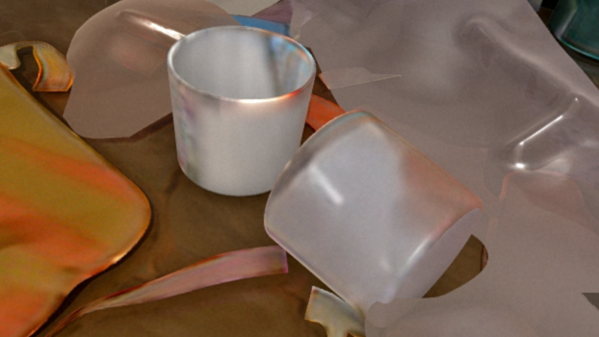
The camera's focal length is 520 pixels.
The real-world distance between the curled offcut at column 60, row 80 and the spot at pixel column 403, row 246 is approximately 15 cm.
The distance between the lens and the white cylindrical container at column 224, row 91 is 18 cm.
In this image, the depth of the curled offcut at column 60, row 80 is roughly 19 cm.
Going straight from the spot at pixel column 89, row 267 to the white cylindrical container at column 224, row 91 covers 8 cm.
From the camera's viewpoint, the closer of the spot at pixel column 403, row 246 and the pinkish offcut at column 192, row 277 is the spot at pixel column 403, row 246.
Of the spot at pixel column 429, row 281 and the spot at pixel column 292, row 133, the one sitting further away is the spot at pixel column 292, row 133.
Comparing the spot at pixel column 282, row 5 and the spot at pixel column 156, row 183, the more distant object is the spot at pixel column 282, row 5.
A string stretched from the pinkish offcut at column 192, row 277 to the spot at pixel column 292, row 133 would measure 5 cm.
